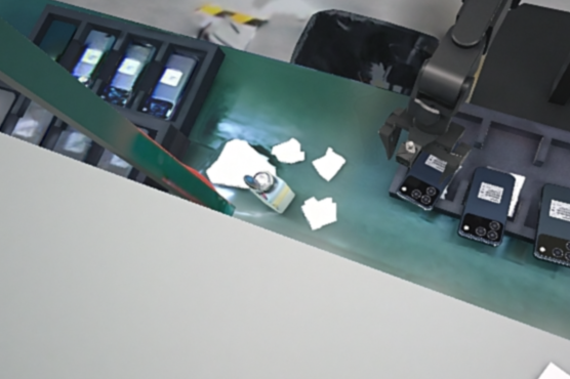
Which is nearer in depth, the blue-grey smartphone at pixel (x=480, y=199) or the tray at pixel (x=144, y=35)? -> The blue-grey smartphone
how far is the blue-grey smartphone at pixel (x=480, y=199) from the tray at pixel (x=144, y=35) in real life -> About 84.3 centimetres
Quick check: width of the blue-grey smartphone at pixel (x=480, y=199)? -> About 7.8 centimetres
